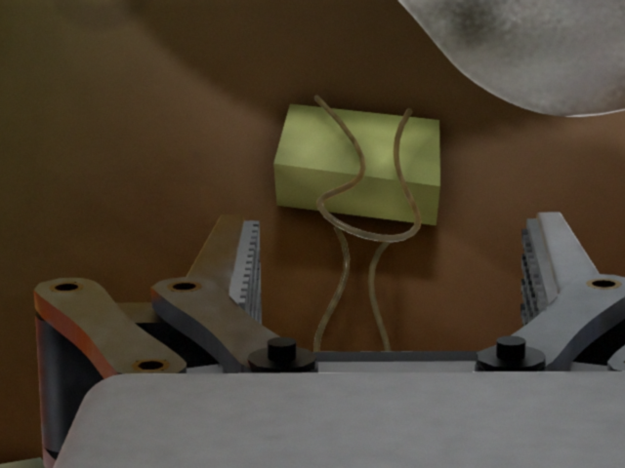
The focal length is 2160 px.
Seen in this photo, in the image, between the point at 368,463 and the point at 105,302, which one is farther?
the point at 105,302

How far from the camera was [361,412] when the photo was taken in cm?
29.8

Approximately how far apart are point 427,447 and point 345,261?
22.3 centimetres

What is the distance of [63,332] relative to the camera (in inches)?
14.02

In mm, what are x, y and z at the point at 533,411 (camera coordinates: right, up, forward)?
(30, -25, 297)

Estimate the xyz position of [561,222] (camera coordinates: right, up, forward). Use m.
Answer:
(0.048, 0.002, 0.419)

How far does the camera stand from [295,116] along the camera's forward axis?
1.681 ft

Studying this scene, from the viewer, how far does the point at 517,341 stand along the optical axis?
12.86 inches

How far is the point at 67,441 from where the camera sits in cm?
29.5

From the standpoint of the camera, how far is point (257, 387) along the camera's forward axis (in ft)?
1.013

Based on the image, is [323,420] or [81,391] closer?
[323,420]

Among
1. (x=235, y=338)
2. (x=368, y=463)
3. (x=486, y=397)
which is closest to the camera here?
(x=368, y=463)

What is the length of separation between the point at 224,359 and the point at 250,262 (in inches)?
2.50

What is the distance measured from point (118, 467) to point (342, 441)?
0.030m

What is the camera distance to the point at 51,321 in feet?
1.185

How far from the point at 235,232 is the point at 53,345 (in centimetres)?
6.1

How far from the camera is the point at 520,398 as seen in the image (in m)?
0.303
